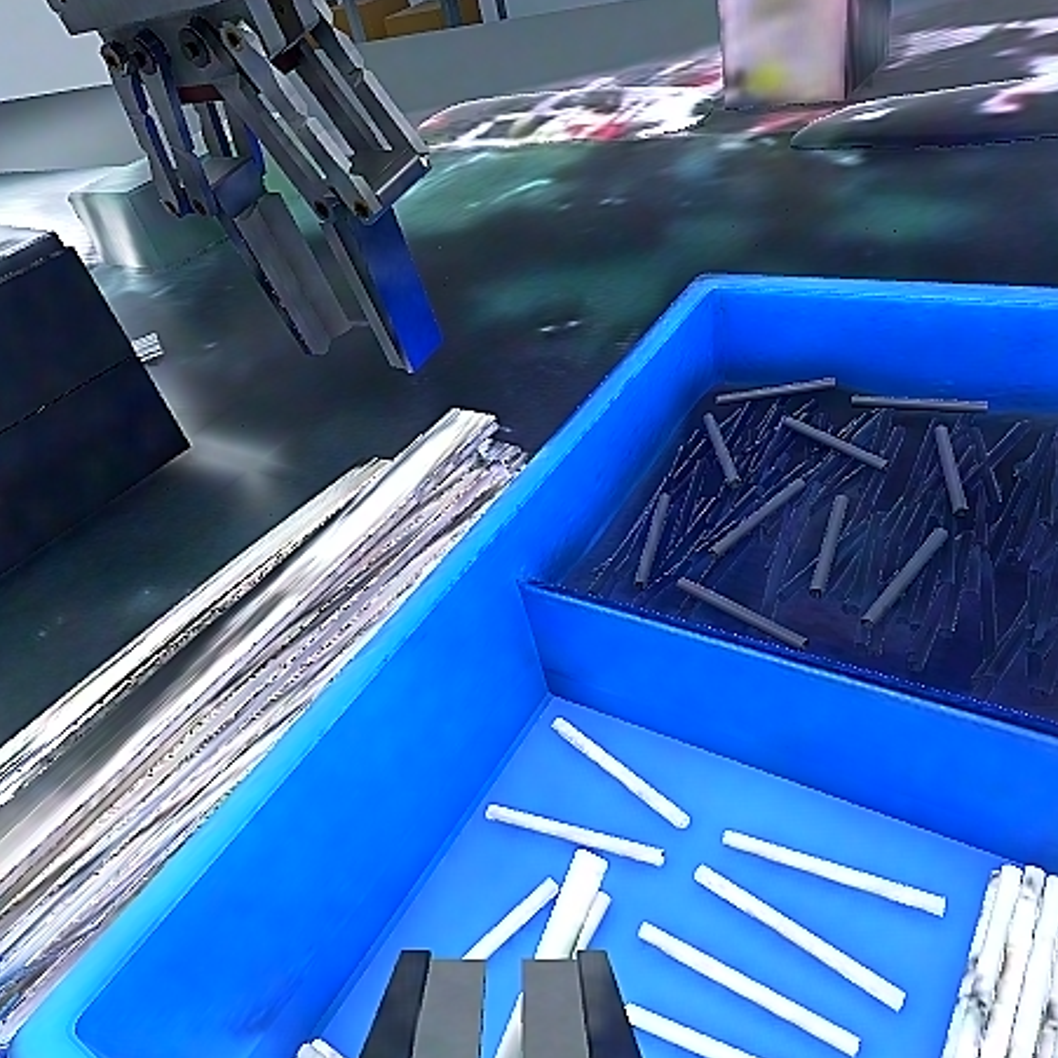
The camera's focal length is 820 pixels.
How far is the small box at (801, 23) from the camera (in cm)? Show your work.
True size: about 17.0 cm
Endpoints: (720, 29), (888, 17)
Apparent size = sqrt((888 - 720)^2 + (29 - 17)^2) = 168 px
Distance = focal length * true size / apparent size = 820 * 17.0 / 168 = 83.0 cm
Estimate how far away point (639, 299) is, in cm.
57.5
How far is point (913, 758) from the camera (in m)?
0.23
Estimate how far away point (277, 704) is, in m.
0.29
